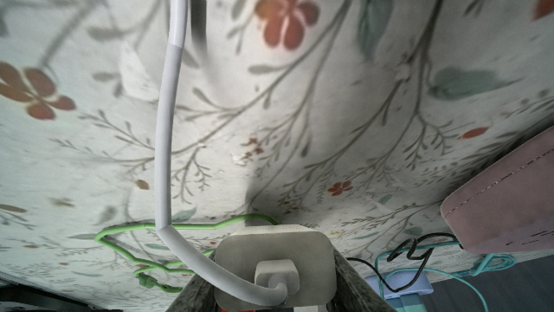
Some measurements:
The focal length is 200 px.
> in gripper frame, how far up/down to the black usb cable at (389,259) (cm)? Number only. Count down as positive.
+10.4
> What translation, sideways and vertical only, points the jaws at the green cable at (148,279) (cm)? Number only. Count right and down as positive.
-13.6, +13.3
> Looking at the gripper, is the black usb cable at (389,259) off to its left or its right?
right
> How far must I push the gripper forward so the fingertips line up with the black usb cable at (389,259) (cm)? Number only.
6.6
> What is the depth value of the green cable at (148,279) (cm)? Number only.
21.8
